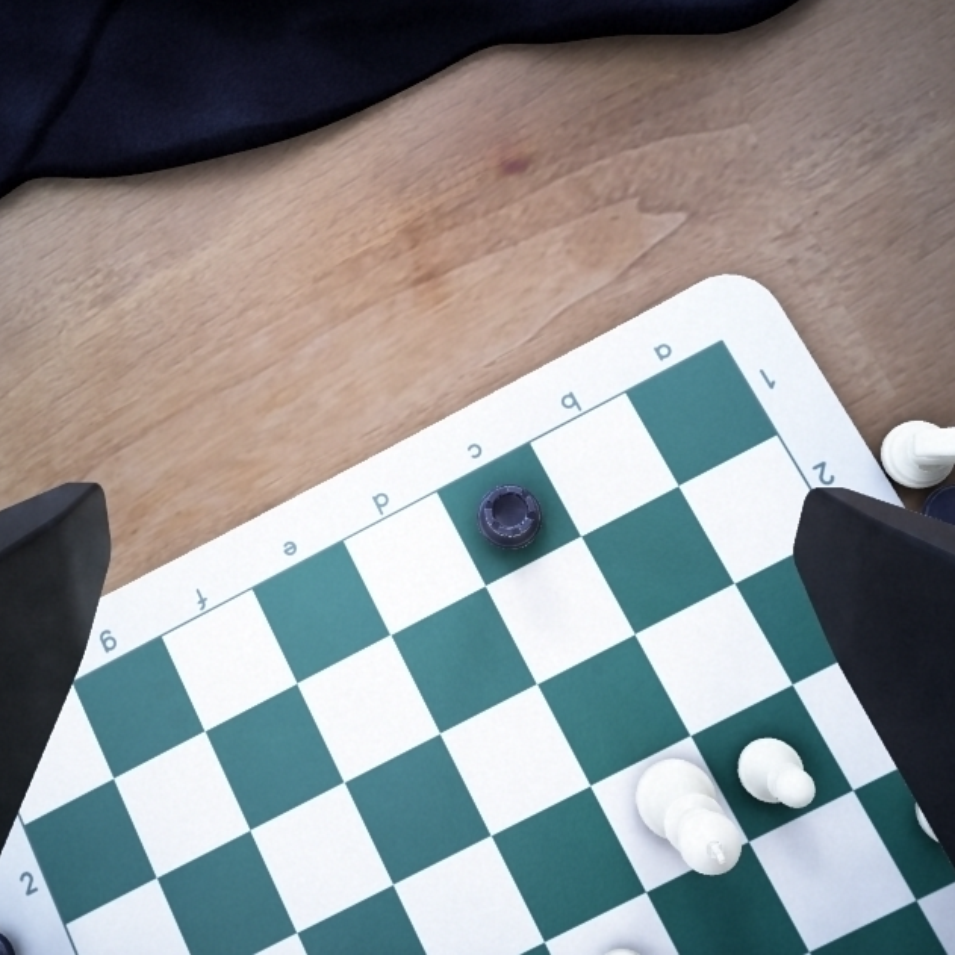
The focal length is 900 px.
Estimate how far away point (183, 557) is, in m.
0.336
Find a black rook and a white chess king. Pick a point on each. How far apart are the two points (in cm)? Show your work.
Black rook: at (507, 512), depth: about 29.2 cm
White chess king: at (680, 810), depth: about 27.0 cm
Offset in the image plane: about 10.1 cm
Depth offset = 29.2 - 27.0 = 2.2 cm
Distance = sqrt(offset in the image plane^2 + depth offset^2) = sqrt(10.1^2 + 2.2^2) = 10.3 cm
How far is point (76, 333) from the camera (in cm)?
35.5
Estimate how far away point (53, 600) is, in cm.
9.4
